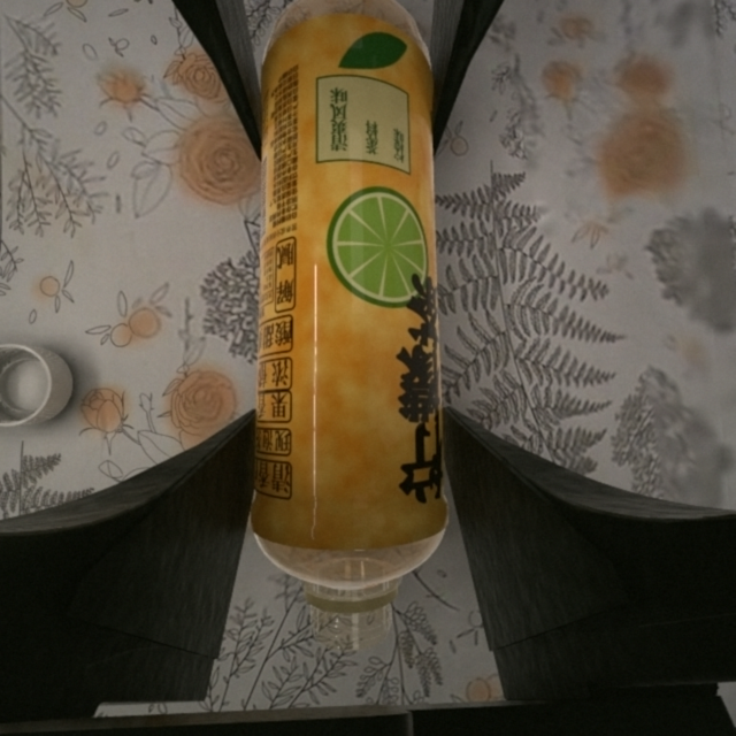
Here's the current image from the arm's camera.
* **lens-to-yellow bottle at (326, 64) distance:** 5 inches.
* **pixel (0, 363) range from camera:** 6 inches.
* **pixel (685, 51) distance from viewpoint:** 8 inches.
* **pixel (298, 638) distance to camera:** 7 inches.
* **true distance pixel (734, 194) to the yellow bottle at (326, 64):** 8 inches.
